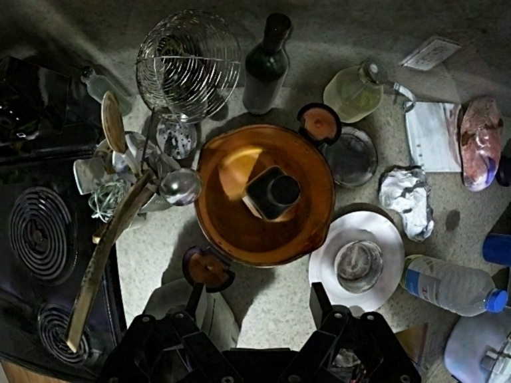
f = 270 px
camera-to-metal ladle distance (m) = 0.317
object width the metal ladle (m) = 0.058
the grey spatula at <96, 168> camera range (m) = 0.341
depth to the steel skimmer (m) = 0.336
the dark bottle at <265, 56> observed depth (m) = 0.332
